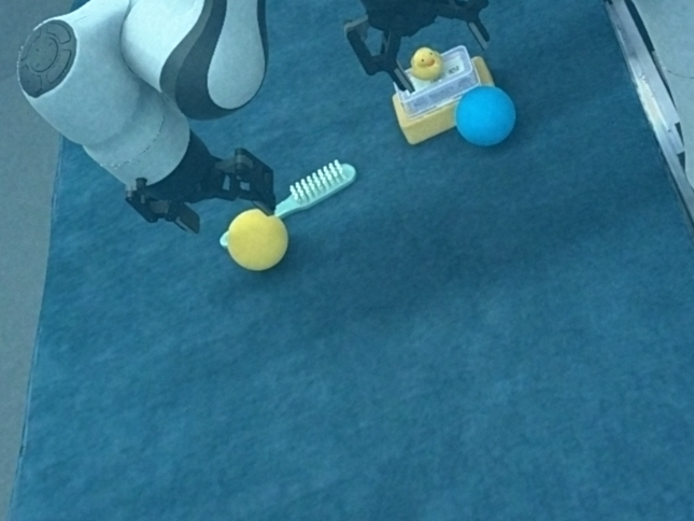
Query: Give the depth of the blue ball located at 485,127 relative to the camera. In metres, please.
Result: 1.72 metres
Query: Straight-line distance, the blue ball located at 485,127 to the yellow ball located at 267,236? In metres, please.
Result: 0.26 metres
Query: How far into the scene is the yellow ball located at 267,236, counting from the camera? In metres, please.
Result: 1.74 metres
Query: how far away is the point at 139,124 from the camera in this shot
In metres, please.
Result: 1.51 metres
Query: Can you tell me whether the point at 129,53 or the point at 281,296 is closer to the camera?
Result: The point at 129,53
